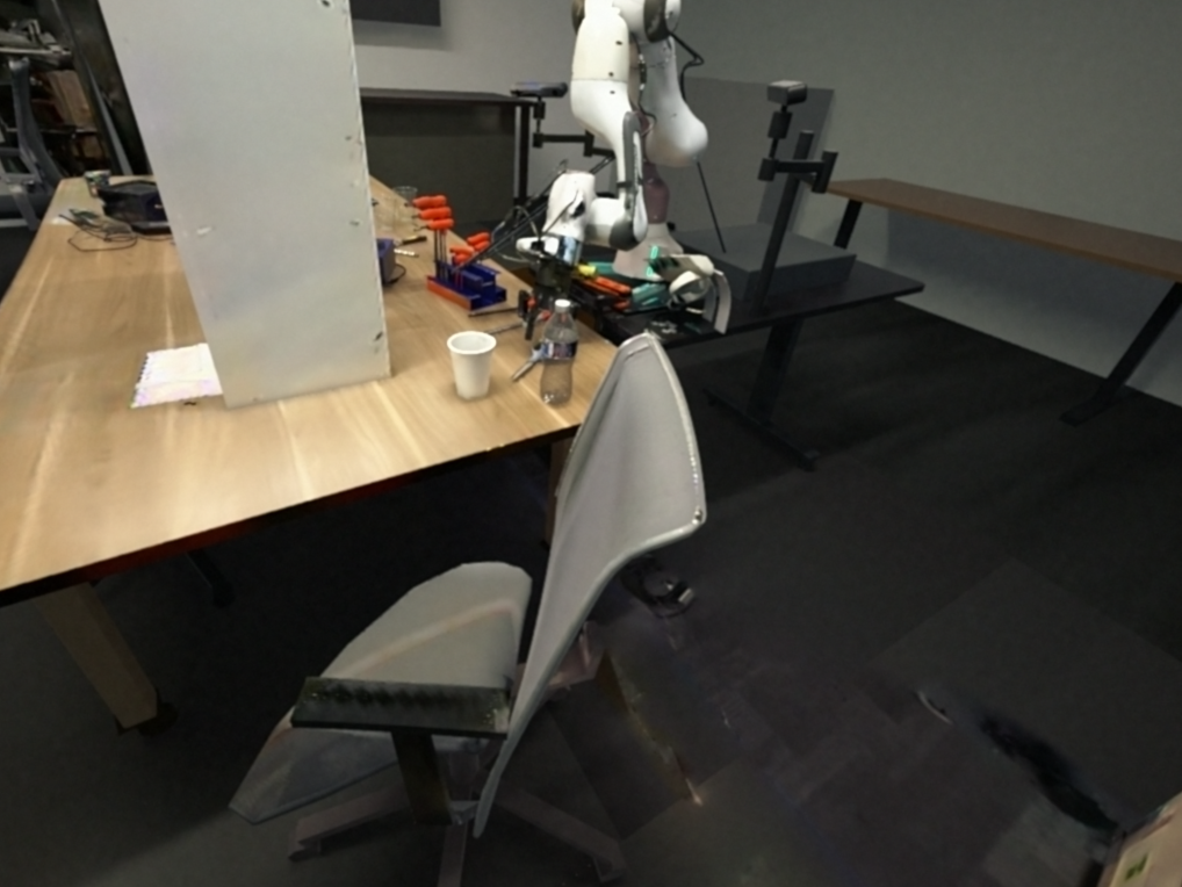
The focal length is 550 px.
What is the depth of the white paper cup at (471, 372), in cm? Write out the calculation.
True size ≈ 13.0 cm
Edges: (471, 332), (471, 399)
Size in the image = 399 − 332 = 67 px
Depth = focal length × true size / size in the image = 550 × 13.0 / 67 = 106.7 cm
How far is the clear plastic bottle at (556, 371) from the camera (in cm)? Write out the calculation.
True size ≈ 18.6 cm
Edges: (554, 406), (562, 311)
Size in the image = √((562 − 554)² + (406 − 311)²) = 95 px
Depth = focal length × true size / size in the image = 550 × 18.6 / 95 = 107.7 cm
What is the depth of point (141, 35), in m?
0.69
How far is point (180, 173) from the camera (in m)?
0.78
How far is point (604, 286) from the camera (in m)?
1.45
